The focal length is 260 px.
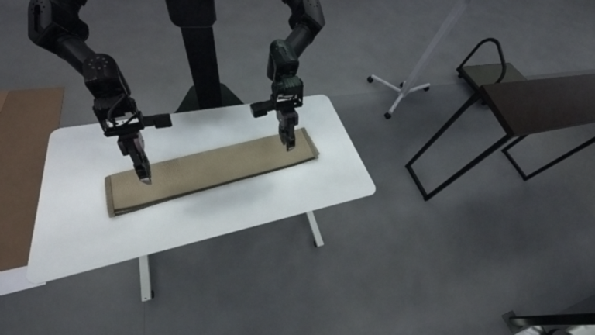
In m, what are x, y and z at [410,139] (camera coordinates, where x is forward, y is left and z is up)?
(2.385, -1.050, 0.262)

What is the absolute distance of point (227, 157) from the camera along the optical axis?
1.049 m

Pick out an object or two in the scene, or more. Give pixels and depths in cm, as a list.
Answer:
- long brown slab (188, 180): 97.2 cm

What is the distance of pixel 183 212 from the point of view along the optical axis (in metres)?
0.915

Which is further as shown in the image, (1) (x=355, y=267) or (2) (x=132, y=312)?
(1) (x=355, y=267)

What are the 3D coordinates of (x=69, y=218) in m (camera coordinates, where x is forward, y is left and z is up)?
(0.849, 0.752, -0.167)

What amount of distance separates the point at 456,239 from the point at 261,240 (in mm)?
1443

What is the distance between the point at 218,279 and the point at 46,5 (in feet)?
4.595

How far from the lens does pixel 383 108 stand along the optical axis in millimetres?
2540

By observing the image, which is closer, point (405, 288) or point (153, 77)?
point (405, 288)

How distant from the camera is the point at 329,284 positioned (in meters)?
1.615

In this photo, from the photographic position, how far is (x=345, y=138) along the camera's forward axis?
1208 mm

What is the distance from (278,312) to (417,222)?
1190 millimetres

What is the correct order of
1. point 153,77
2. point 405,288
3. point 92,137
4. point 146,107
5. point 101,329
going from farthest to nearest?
1. point 153,77
2. point 146,107
3. point 405,288
4. point 101,329
5. point 92,137

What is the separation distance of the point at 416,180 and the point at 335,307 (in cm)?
118.5

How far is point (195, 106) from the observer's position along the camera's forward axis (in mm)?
1773

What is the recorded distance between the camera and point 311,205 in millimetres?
1001

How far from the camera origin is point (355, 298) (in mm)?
1599
